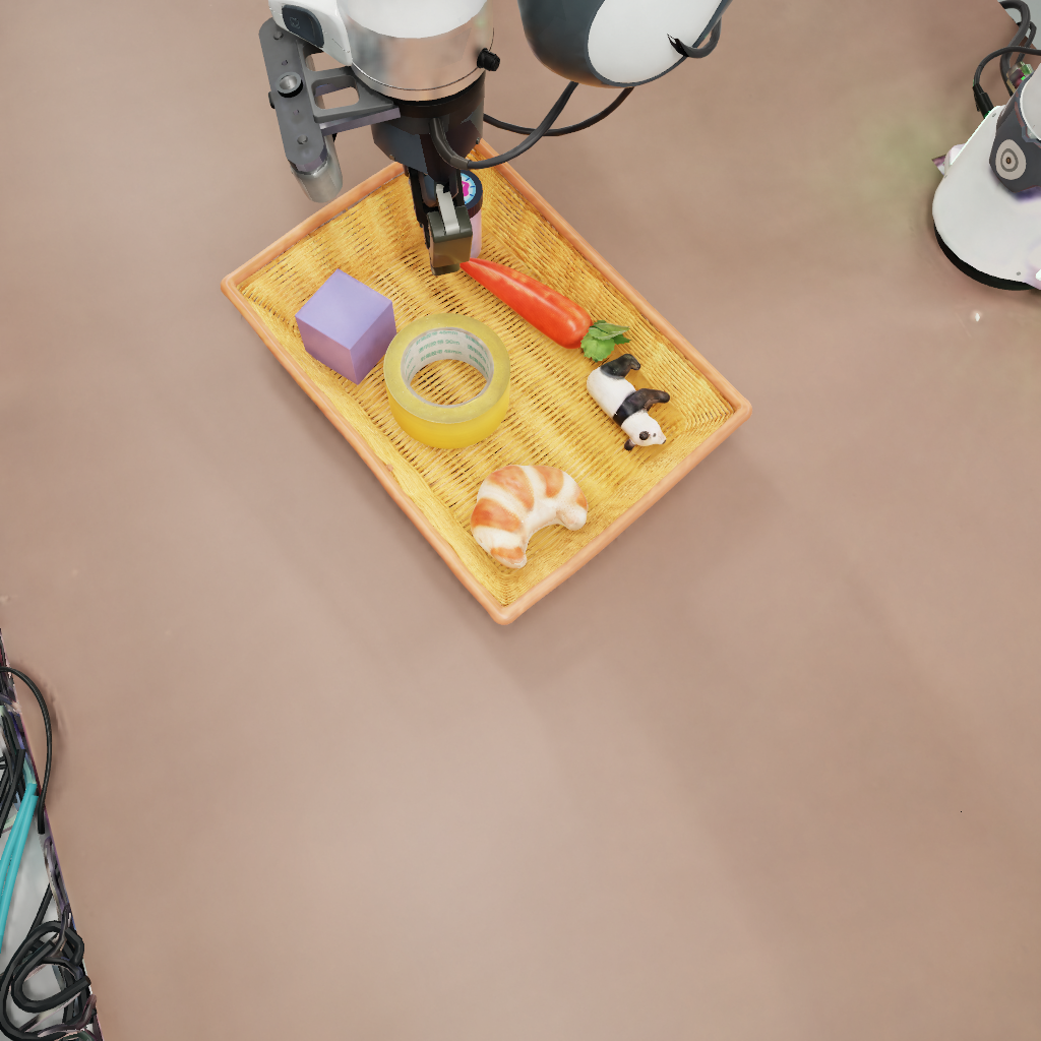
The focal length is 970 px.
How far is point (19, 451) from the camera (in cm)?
85.8
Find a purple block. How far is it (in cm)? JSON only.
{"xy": [344, 321], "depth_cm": 83.8}
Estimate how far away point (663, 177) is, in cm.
99.8
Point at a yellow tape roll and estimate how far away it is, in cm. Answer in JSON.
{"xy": [433, 432], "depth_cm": 83.6}
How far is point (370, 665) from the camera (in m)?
0.80
